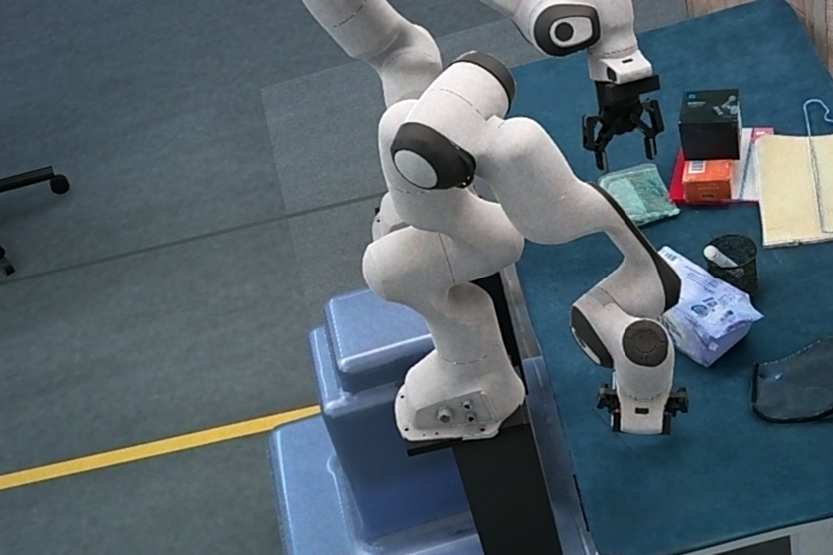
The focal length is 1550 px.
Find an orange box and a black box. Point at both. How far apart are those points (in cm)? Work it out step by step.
Orange box: at (702, 187), depth ~ 288.9 cm
Black box: at (721, 125), depth ~ 285.5 cm
Gap across the image ~ 11.4 cm
Depth gap = 288.9 - 285.5 = 3.4 cm
Straight-line distance = sqrt(gap across the image**2 + depth gap**2) = sqrt(11.4**2 + 3.4**2) = 11.9 cm
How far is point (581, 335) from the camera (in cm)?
229.4
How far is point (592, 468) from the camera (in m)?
2.521
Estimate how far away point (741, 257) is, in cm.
274.3
